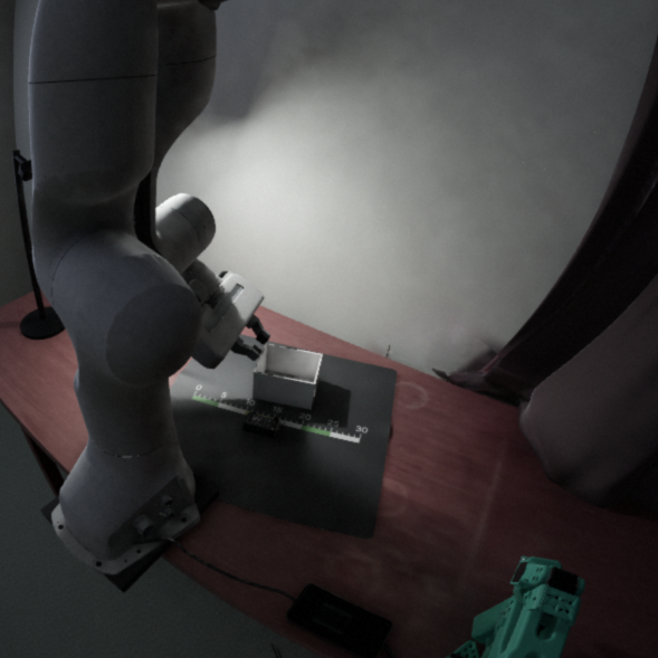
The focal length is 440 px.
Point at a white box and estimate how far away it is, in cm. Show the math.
Location: (297, 374)
Edge pixels: (254, 369), (318, 382)
Size in the image = √((318 - 254)² + (382 - 369)²) = 65 px
Actual size ≈ 11.4 cm
Depth = focal length · actual size / size in the image = 440 · 11.4 / 65 = 77.2 cm
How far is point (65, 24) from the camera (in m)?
0.226
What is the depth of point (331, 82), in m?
0.760
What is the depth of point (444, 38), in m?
0.636
